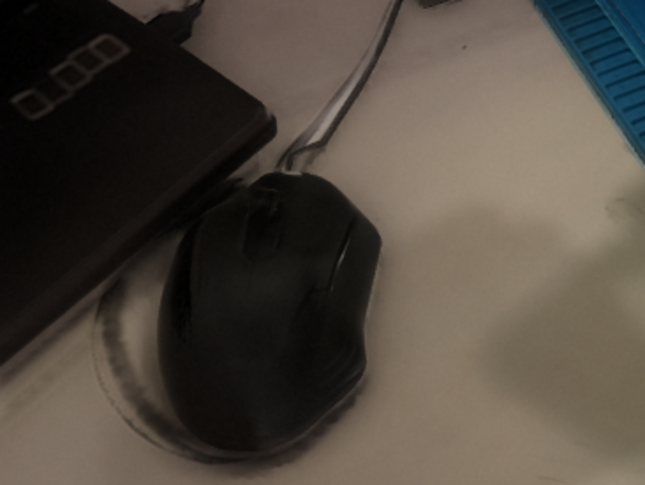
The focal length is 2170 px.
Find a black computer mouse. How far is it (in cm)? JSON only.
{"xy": [300, 263], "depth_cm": 72.6}
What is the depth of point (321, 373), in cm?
71.6
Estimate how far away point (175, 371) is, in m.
0.716
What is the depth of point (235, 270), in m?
0.719
